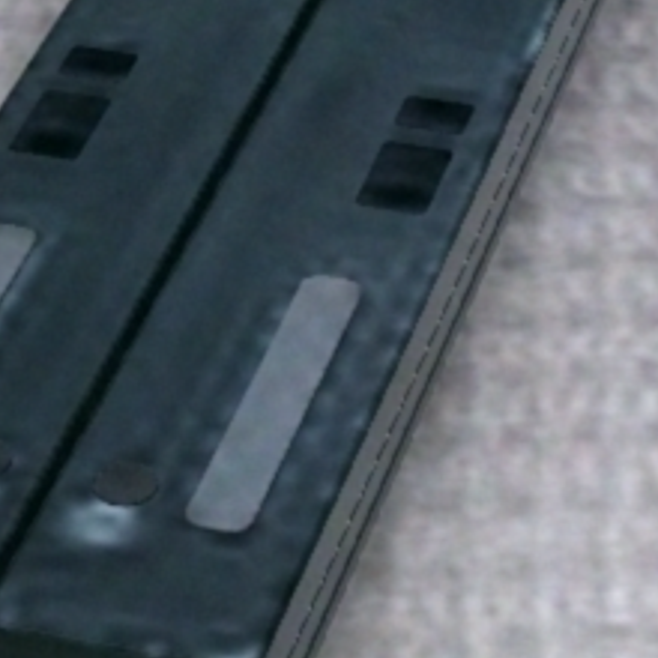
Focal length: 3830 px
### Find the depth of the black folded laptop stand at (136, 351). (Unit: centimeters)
42.2 centimeters

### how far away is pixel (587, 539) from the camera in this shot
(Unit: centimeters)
42.3 centimeters

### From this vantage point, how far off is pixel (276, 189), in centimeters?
44.6 centimeters

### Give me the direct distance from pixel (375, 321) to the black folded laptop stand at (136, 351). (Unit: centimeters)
2.7 centimeters

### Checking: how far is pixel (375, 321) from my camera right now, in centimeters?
42.5 centimeters

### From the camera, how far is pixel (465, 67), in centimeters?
46.6 centimeters

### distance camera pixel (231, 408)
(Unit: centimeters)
41.4 centimeters

